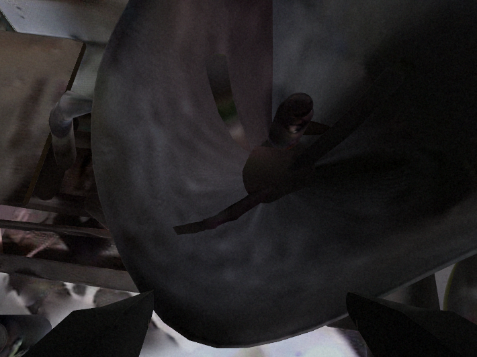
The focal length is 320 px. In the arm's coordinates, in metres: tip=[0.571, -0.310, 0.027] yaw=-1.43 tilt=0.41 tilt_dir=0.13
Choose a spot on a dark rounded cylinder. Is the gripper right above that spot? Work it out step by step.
Dark rounded cylinder: at (295, 109)
Where the gripper would land: (235, 302)
Error right in the image ~ 0.050 m
Error up in the image ~ 0.144 m
Image right, in the arm's axes = (cos(yaw), sin(yaw)) = (cos(-1.43), sin(-1.43)) = (0.140, -0.990)
Image up, in the arm's axes = (-sin(yaw), cos(yaw)) = (0.990, 0.140)
Move = error right * image right + error up * image up = 0.050 * (0.140, -0.990) + 0.144 * (0.990, 0.140) = (0.150, -0.029) m
New position = tip + move = (0.571, -0.310) + (0.150, -0.029) = (0.721, -0.339) m
Length of the move = sqrt(0.150**2 + (-0.029)**2) = 0.153 m
Lined up (within 0.02 m)? 0.153 >= 0.02, so no
